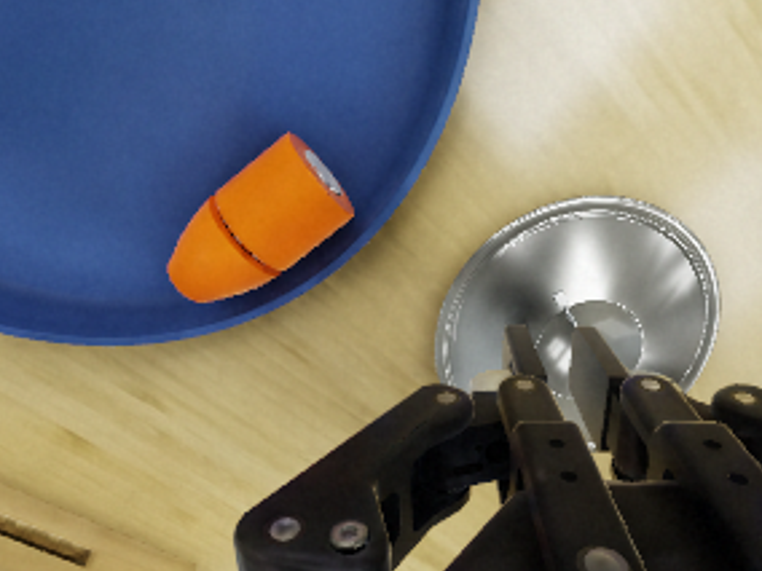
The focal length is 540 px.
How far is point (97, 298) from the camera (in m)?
0.20
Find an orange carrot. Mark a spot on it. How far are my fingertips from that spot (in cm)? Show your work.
Where the fingertips would meet: at (550, 355), depth ≈ 17.0 cm
Orange carrot: at (269, 242), depth ≈ 16.6 cm
Ahead = object depth − fingertip depth = 16.6 − 17.0 = -0.4 cm
Right of the fingertips ≈ -8.6 cm
Down from the fingertips ≈ -3.4 cm
Total distance = √(ahead² + right² + down²) = √((-0.4)² + (-8.6)² + (-3.4)²) = 9.3 cm
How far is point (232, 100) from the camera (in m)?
0.18
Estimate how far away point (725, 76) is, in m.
0.19
